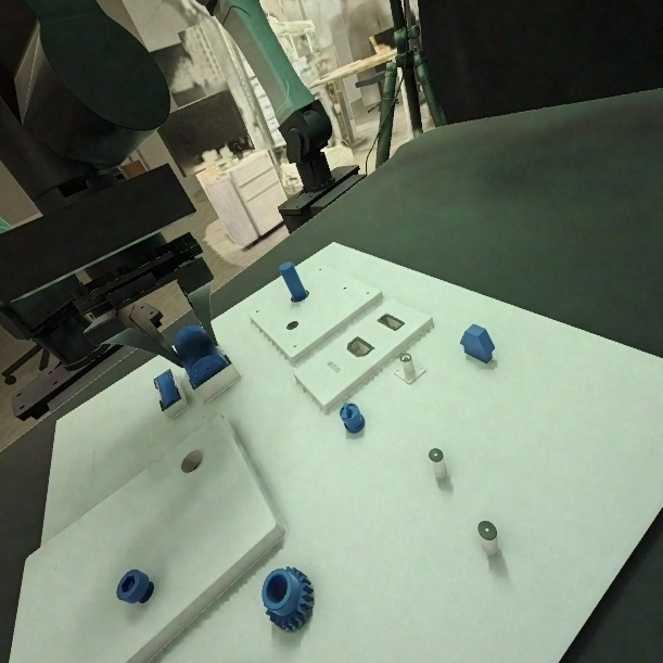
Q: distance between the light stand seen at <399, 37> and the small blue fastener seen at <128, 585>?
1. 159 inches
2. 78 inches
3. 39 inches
3
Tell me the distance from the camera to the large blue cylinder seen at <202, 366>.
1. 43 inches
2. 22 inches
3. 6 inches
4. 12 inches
4
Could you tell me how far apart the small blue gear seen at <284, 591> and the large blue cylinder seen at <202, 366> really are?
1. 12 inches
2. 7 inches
2
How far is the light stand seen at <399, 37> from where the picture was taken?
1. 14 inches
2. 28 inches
2
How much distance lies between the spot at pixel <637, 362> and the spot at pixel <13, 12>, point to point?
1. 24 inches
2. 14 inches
2
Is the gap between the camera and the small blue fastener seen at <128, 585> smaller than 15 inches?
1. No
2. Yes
2
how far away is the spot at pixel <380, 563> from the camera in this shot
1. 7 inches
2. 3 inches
1
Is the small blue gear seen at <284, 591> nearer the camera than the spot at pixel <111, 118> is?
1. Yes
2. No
2
